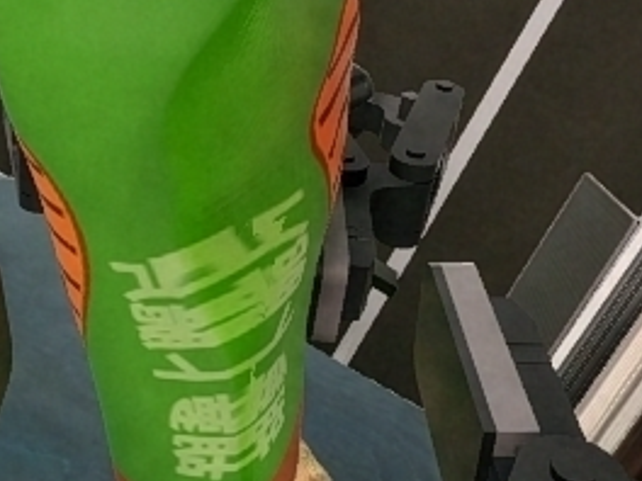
[INFO] range to the dark rectangular panel located at 553,304: 1283 mm.
[INFO] measured depth of the spot at 278,54: 132 mm.
[INFO] distance between the dark rectangular panel located at 553,304 and the spot at 59,205: 1203 mm.
[INFO] the spot at 227,183 depth estimate: 139 mm.
[INFO] the spot at 1,329 distance to camera: 139 mm.
[INFO] the spot at 59,205 z-depth: 136 mm.
